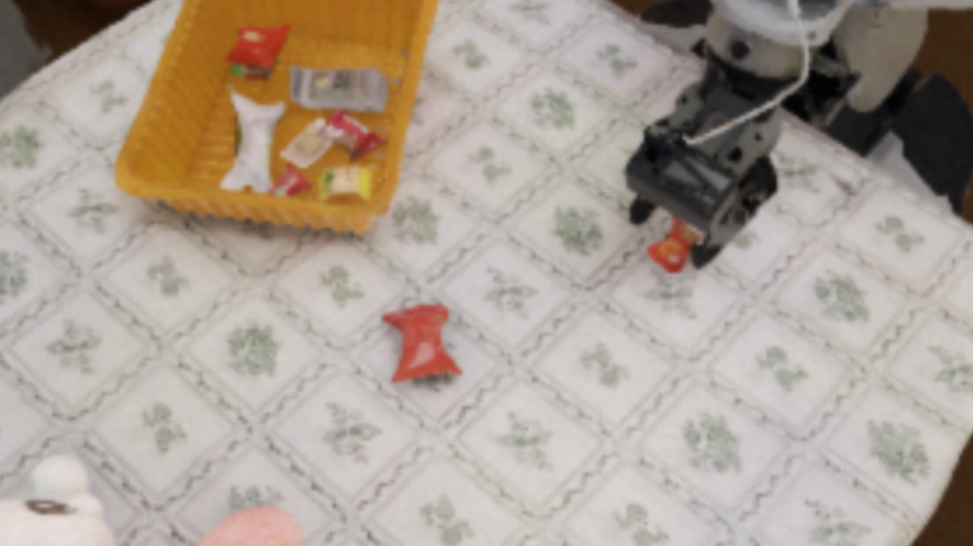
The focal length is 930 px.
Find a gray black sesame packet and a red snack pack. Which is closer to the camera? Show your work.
Gray black sesame packet: at (369, 89), depth ≈ 81.1 cm
Red snack pack: at (411, 327), depth ≈ 68.1 cm
Comparison: 68.1 < 81.1
Answer: red snack pack
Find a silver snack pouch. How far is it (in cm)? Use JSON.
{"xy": [257, 176], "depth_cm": 77.2}
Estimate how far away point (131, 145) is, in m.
0.715
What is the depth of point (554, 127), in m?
0.823
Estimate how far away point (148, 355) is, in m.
0.695
